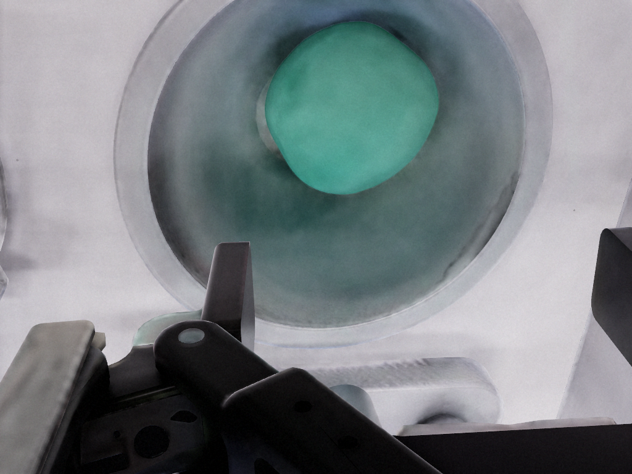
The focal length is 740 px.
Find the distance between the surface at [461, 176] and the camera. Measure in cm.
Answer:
32.3
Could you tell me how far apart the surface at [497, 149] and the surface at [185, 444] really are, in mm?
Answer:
221
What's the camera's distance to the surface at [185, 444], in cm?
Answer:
11.8
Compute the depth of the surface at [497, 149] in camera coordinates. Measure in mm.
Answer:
305
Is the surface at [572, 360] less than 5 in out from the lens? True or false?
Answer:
False.
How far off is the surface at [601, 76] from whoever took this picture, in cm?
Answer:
28.0
